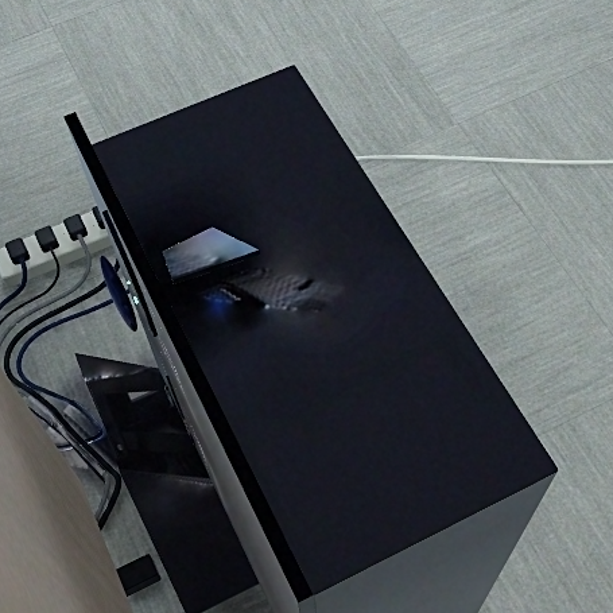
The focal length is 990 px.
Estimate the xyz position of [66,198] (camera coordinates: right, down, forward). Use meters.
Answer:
(-0.365, -0.164, 1.510)

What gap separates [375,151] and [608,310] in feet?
1.40

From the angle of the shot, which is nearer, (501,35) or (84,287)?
(84,287)

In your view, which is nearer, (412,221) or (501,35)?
(412,221)

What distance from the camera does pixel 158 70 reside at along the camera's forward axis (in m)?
1.63

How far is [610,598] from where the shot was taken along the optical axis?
1193mm

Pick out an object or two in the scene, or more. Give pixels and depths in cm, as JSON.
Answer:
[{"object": "thin rectangular slab", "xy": [201, 256], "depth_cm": 80.5}]

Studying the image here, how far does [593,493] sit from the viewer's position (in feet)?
4.13

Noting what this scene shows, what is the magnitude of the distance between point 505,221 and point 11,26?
2.947ft

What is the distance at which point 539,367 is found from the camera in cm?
134.7

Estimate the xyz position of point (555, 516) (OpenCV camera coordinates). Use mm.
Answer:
(315, 266, 1245)

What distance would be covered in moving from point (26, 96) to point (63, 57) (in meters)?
0.10

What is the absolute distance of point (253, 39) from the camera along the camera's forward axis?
65.19 inches

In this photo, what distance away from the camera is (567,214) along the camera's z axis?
1466mm

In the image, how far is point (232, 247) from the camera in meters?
0.81

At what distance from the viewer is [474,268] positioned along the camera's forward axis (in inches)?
56.14

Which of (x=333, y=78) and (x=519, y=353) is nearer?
(x=519, y=353)

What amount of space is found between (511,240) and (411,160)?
20.2cm
